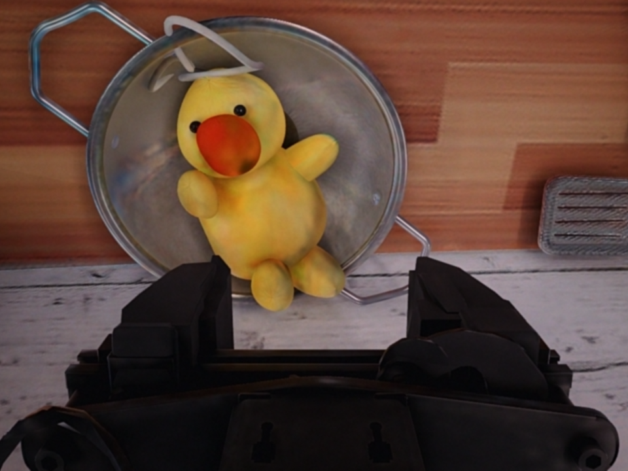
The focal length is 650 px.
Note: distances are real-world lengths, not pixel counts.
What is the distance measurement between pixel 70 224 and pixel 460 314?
163 mm

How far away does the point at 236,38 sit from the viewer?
0.192 meters

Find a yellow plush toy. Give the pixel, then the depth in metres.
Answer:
(263, 209), 0.201 metres

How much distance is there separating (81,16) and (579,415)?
0.153m

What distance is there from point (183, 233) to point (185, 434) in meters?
0.128

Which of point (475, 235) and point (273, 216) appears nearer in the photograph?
point (273, 216)

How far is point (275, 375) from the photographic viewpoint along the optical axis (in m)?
0.124

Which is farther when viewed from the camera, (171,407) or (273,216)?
(273,216)

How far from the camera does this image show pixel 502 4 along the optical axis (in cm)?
21.0

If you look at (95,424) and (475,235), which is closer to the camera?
(95,424)

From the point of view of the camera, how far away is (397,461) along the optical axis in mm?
88

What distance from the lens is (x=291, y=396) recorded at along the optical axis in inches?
4.13

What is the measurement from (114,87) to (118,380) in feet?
0.299

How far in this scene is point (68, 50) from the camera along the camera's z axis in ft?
0.672

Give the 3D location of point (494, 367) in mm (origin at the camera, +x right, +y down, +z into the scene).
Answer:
(32, 23, 114)

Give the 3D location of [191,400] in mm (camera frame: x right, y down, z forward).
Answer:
(-20, 27, 106)

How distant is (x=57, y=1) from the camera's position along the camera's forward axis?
197 millimetres

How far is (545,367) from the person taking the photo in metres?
0.125
